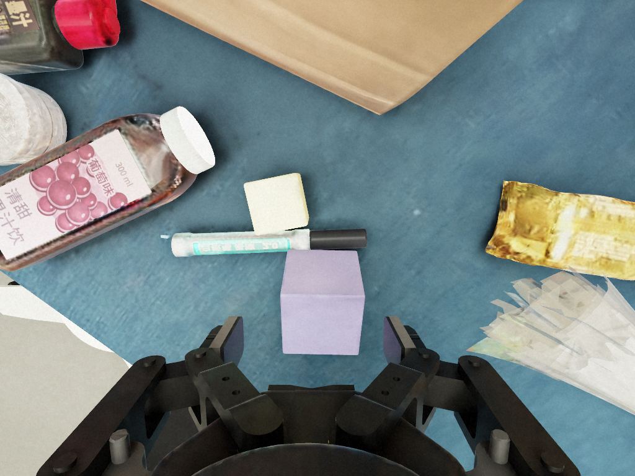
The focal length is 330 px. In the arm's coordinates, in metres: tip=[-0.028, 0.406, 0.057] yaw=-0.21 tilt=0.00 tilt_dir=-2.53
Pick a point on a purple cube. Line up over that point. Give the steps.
Purple cube: pixel (324, 277)
Spot straight below the gripper: (313, 318)
Error right in the image ≈ 0.006 m
Error up in the image ≈ 0.023 m
Image right, in the arm's axes = (cos(yaw), sin(yaw)) = (cos(-0.21), sin(-0.21)) = (0.978, -0.208)
Image up, in the arm's axes = (-sin(yaw), cos(yaw)) = (0.208, 0.978)
Move = error right × image right + error up × image up = 0.006 × (0.978, -0.208) + 0.023 × (0.208, 0.978) = (0.011, 0.021) m
Goal = tip + move = (-0.028, 0.406) + (0.011, 0.021) = (-0.017, 0.427) m
Distance to move = √(0.011² + 0.021²) = 0.024 m
Lined up before moving (within 0.02 m)? 0.024 ≥ 0.02, so no
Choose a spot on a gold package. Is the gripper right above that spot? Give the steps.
Gold package: pixel (572, 228)
Spot straight below the gripper: (313, 318)
Error right in the image ≈ 0.158 m
Error up in the image ≈ 0.053 m
Image right, in the arm's axes = (cos(yaw), sin(yaw)) = (cos(-0.21), sin(-0.21)) = (0.978, -0.208)
Image up, in the arm's axes = (-sin(yaw), cos(yaw)) = (0.208, 0.978)
Move = error right × image right + error up × image up = 0.158 × (0.978, -0.208) + 0.053 × (0.208, 0.978) = (0.166, 0.019) m
Goal = tip + move = (-0.028, 0.406) + (0.166, 0.019) = (0.138, 0.425) m
Distance to move = √(0.166² + 0.019²) = 0.167 m
Lined up (within 0.02 m)? 0.167 ≥ 0.02, so no
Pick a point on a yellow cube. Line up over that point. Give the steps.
Yellow cube: pixel (266, 212)
Spot straight below the gripper: (313, 318)
Error right in the image ≈ -0.031 m
Error up in the image ≈ 0.062 m
Image right, in the arm's axes = (cos(yaw), sin(yaw)) = (cos(-0.21), sin(-0.21)) = (0.978, -0.208)
Image up, in the arm's axes = (-sin(yaw), cos(yaw)) = (0.208, 0.978)
Move = error right × image right + error up × image up = -0.031 × (0.978, -0.208) + 0.062 × (0.208, 0.978) = (-0.017, 0.067) m
Goal = tip + move = (-0.028, 0.406) + (-0.017, 0.067) = (-0.045, 0.473) m
Distance to move = √((-0.017)² + 0.067²) = 0.069 m
Lined up before moving (within 0.02 m)? 0.069 ≥ 0.02, so no
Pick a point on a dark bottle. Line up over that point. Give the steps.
Dark bottle: pixel (129, 162)
Spot straight below the gripper: (313, 318)
Error right in the image ≈ -0.113 m
Error up in the image ≈ 0.094 m
Image right, in the arm's axes = (cos(yaw), sin(yaw)) = (cos(-0.21), sin(-0.21)) = (0.978, -0.208)
Image up, in the arm's axes = (-sin(yaw), cos(yaw)) = (0.208, 0.978)
Move = error right × image right + error up × image up = -0.113 × (0.978, -0.208) + 0.094 × (0.208, 0.978) = (-0.091, 0.115) m
Goal = tip + move = (-0.028, 0.406) + (-0.091, 0.115) = (-0.119, 0.521) m
Distance to move = √((-0.091)² + 0.115²) = 0.147 m
Lined up before moving (within 0.02 m)? 0.147 ≥ 0.02, so no
